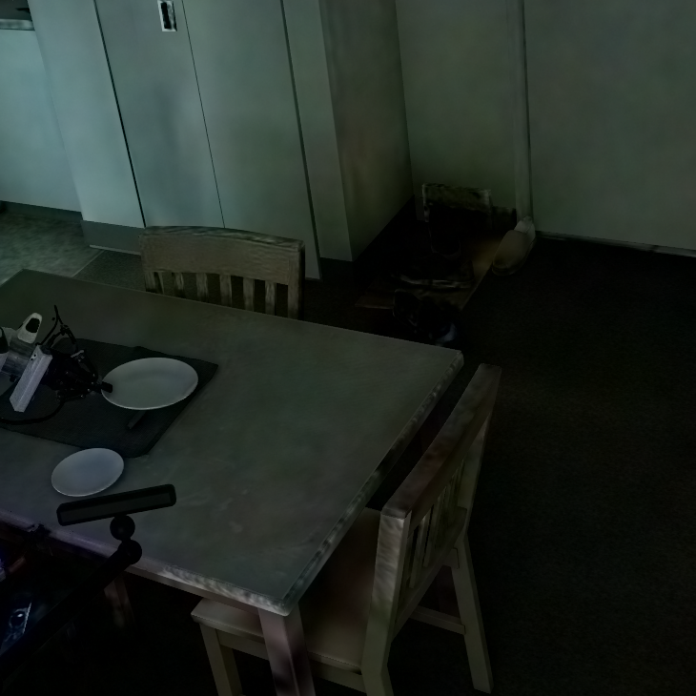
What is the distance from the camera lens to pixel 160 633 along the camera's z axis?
116.49 inches

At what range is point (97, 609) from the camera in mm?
3049

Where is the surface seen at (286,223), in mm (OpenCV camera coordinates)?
(-216, -438, 4172)

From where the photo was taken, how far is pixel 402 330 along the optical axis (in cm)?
395.2

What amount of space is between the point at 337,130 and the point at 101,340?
147.6 cm

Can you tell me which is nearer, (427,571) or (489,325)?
(427,571)

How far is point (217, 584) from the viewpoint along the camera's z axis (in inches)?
79.24

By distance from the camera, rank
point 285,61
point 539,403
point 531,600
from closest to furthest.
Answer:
1. point 531,600
2. point 539,403
3. point 285,61

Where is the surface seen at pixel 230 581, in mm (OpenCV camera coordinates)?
(-198, 390, 2011)

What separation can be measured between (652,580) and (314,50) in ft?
6.18

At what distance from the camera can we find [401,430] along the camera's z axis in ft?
7.53

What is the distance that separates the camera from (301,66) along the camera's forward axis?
3.78 metres

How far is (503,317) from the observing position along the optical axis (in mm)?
3943

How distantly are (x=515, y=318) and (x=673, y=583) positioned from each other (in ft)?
4.04

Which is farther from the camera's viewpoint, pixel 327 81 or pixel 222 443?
pixel 327 81

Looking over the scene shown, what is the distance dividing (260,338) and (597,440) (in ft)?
3.95

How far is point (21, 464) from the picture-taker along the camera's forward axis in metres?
2.34
